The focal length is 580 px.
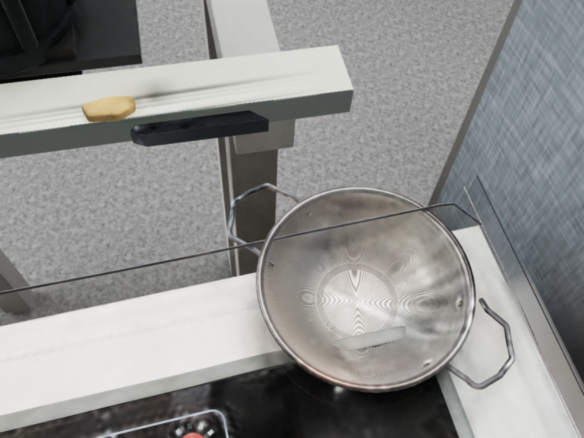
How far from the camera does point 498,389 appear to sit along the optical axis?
0.273 metres

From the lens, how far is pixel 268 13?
1.356ft

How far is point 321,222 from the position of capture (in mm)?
295

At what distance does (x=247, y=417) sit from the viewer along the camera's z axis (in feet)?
0.848

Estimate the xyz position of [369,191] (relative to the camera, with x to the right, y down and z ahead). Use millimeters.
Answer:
(39, -14, 289)

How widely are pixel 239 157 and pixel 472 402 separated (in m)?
0.280

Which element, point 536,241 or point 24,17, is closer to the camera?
point 24,17

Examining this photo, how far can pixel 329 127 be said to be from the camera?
1.186 meters

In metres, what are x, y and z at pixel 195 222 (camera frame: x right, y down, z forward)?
(-0.176, 0.007, 1.059)

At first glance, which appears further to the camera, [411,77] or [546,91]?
[411,77]

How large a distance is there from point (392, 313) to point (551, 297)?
17.1 centimetres

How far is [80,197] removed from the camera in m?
1.079

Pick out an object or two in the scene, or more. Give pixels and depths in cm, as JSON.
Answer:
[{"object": "silver metal wok", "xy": [299, 309], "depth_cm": 28.1}]

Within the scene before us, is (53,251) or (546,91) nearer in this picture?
(546,91)

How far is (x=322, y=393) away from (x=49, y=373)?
0.127 m

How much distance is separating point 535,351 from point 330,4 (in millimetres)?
1245

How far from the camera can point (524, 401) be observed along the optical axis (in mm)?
270

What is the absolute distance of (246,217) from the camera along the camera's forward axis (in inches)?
22.06
